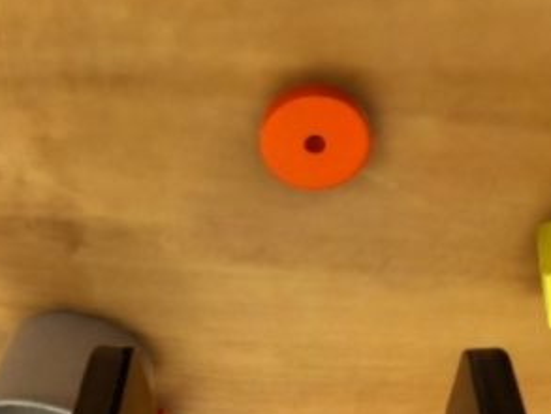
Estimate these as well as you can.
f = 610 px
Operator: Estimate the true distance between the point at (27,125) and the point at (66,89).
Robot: About 0.9 inches.
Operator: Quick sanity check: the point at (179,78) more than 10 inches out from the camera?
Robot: Nope
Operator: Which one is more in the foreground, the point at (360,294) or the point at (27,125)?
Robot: The point at (27,125), by the look of it.
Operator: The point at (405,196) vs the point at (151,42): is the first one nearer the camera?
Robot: Nope
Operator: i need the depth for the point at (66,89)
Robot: About 8.0 inches from the camera.
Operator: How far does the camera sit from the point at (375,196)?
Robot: Maybe 9.0 inches.
